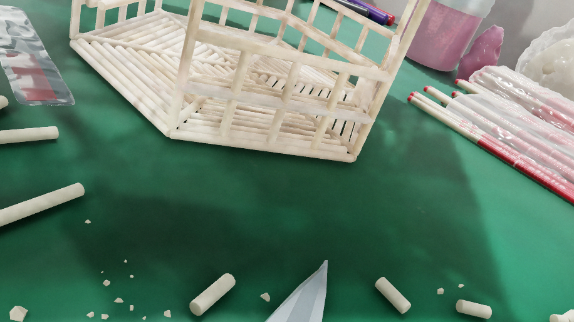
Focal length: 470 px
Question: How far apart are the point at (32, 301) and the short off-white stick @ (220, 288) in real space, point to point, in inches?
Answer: About 1.9 inches

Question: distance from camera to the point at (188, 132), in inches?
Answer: About 7.9 inches

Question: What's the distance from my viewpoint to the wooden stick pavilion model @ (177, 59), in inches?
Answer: About 10.1 inches

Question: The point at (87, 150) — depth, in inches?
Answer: About 6.9 inches

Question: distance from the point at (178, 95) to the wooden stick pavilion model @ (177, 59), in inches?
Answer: About 3.0 inches

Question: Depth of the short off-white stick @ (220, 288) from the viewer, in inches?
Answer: About 5.2 inches

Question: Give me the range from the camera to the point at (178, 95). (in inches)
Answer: About 7.4 inches

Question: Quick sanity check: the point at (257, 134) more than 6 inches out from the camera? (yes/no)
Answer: Yes

